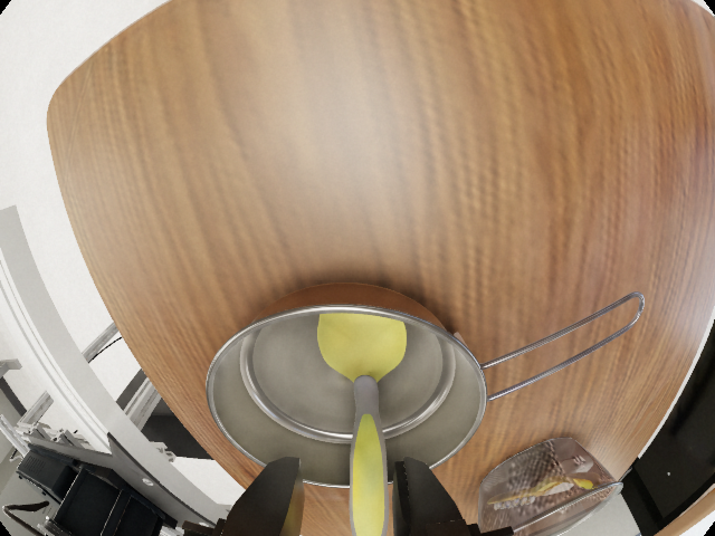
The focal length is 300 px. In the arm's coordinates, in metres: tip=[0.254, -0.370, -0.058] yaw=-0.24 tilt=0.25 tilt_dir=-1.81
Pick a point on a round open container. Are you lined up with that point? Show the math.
Round open container: pixel (541, 489)
Going straight down, the gripper lands at: (349, 407)
Offset right in the image ≈ 0.109 m
Offset up in the image ≈ -0.054 m
Image right, in the arm's axes = (cos(yaw), sin(yaw)) = (cos(-0.24), sin(-0.24)) = (0.971, -0.238)
Image up, in the arm's axes = (-sin(yaw), cos(yaw)) = (0.238, 0.971)
Move = offset right × image right + offset up × image up = 0.109 × (0.971, -0.238) + (-0.054) × (0.238, 0.971) = (0.093, -0.078) m
New position = tip + move = (0.254, -0.370) + (0.093, -0.078) = (0.347, -0.448) m
Length of the move = √(0.093² + (-0.078)²) = 0.121 m
Lined up (within 0.02 m)? 0.121 ≥ 0.02, so no
